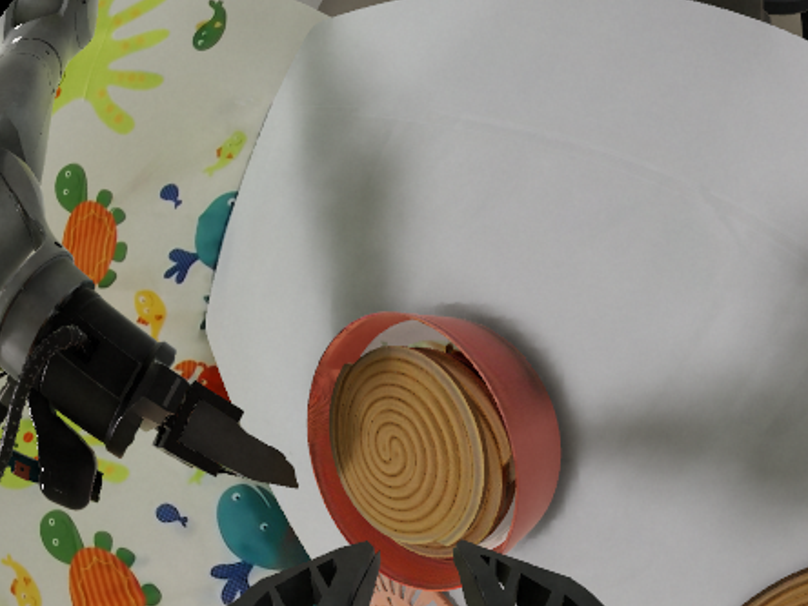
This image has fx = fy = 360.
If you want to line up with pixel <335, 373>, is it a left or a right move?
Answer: left
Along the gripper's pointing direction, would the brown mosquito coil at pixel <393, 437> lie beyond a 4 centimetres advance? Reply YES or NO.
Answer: YES
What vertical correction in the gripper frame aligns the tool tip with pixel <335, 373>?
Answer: up 3.9 centimetres
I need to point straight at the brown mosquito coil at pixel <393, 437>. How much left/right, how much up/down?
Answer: left 1.3 centimetres and up 0.9 centimetres
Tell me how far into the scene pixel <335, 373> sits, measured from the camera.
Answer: approx. 23.7 centimetres
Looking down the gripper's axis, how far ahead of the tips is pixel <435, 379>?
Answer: approx. 7.9 centimetres
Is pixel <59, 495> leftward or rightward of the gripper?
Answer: left
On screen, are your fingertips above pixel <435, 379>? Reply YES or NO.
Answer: NO
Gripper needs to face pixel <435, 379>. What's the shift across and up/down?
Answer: right 0.9 centimetres and up 4.4 centimetres
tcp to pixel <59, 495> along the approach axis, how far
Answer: approx. 0.5 centimetres
